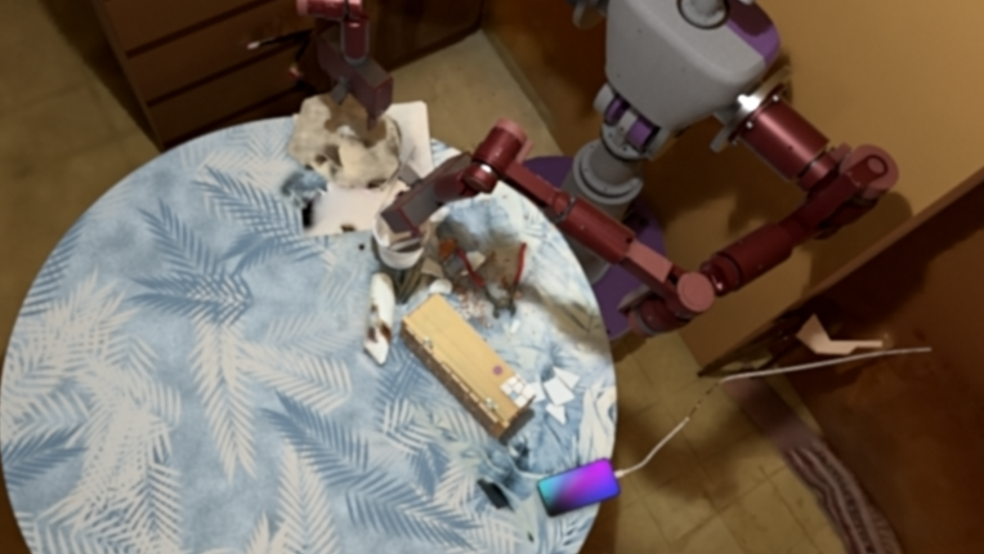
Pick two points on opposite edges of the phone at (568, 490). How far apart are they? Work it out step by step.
Real size ≈ 15.6 cm
Edges: (541, 500), (615, 475)
Size in the image = √((615 − 541)² + (500 − 475)²) = 78 px
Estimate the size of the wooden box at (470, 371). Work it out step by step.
Real size ≈ 27.9 cm
Edges: (412, 311), (516, 417)
Size in the image = √((516 − 412)² + (417 − 311)²) = 148 px
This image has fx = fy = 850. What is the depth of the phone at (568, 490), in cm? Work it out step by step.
Depth = focal length × real size / size in the image = 850 × 15.6 / 78 = 170.0 cm
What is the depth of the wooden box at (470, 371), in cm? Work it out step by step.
Depth = focal length × real size / size in the image = 850 × 27.9 / 148 = 160.2 cm
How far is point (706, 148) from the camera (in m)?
2.051
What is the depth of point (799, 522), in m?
2.441
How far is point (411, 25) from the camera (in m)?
2.601
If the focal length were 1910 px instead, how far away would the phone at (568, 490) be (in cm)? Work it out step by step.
Depth = focal length × real size / size in the image = 1910 × 15.6 / 78 = 382.0 cm
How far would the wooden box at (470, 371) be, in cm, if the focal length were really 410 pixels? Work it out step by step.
Depth = focal length × real size / size in the image = 410 × 27.9 / 148 = 77.3 cm
